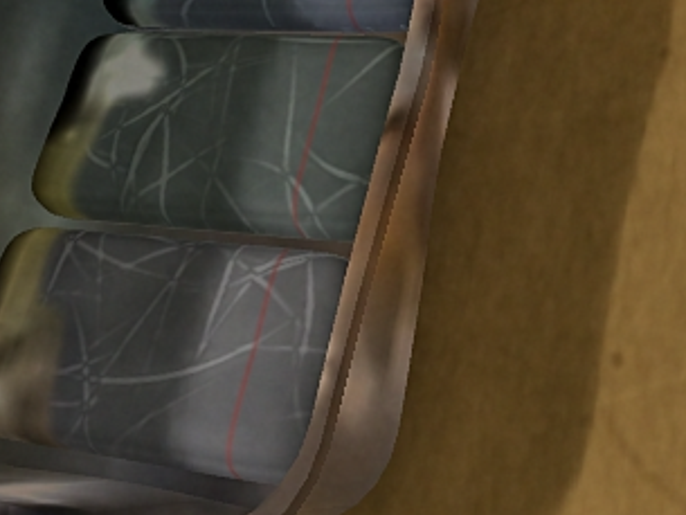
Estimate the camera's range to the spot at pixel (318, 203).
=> About 222 millimetres.
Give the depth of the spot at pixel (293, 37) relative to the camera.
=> About 241 millimetres.
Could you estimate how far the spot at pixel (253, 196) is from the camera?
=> About 229 millimetres.
